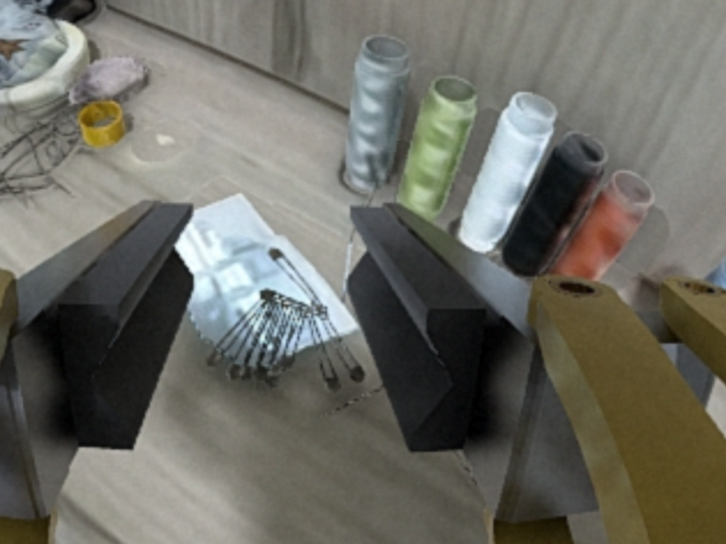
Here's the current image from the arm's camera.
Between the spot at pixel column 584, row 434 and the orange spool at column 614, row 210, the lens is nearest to the spot at pixel column 584, row 434.
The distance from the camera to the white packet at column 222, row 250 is 17.9 centimeters.
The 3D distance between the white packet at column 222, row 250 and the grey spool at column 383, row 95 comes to 7.0 centimeters.
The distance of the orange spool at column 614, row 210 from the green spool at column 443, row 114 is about 5.5 centimeters.
